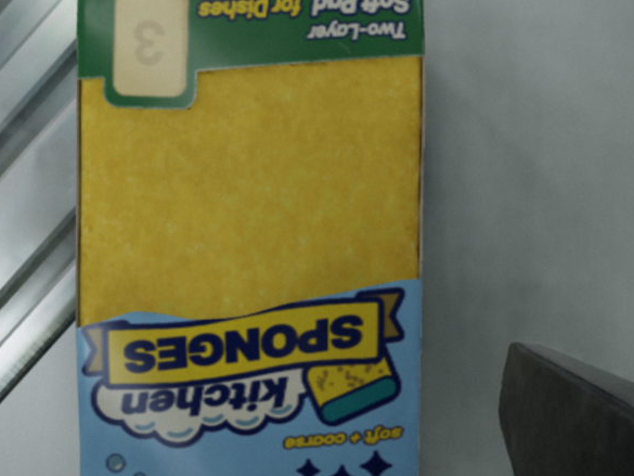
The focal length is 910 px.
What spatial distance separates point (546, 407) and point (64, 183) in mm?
171

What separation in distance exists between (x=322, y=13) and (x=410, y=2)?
1.7 centimetres

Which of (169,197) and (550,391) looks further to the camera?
(169,197)

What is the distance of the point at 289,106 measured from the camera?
18.1cm

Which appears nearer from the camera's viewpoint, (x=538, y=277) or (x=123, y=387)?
(x=123, y=387)

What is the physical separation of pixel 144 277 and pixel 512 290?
0.11 m

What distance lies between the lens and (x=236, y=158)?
18.0cm

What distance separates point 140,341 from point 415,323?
2.17 inches

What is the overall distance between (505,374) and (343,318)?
5.3 cm

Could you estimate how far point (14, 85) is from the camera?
0.811ft

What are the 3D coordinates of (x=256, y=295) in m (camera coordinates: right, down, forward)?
(-0.012, 0.011, 0.182)

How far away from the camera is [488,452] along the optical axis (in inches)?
9.85

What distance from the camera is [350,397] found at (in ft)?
0.60

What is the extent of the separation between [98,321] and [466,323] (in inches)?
4.23

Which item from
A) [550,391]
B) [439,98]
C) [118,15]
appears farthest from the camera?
[439,98]

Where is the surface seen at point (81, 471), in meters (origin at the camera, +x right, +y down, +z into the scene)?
(-0.048, 0.047, 0.185)

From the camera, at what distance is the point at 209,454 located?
0.597ft

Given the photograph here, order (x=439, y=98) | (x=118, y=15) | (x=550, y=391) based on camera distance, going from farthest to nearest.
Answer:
(x=439, y=98), (x=118, y=15), (x=550, y=391)

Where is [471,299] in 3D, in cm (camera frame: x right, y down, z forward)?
(4.2, 1.7, 24.9)

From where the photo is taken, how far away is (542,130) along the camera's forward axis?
0.810ft

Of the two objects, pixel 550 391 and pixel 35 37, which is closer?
pixel 550 391

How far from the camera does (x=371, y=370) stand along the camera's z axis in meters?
0.18

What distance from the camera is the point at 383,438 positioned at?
183 millimetres
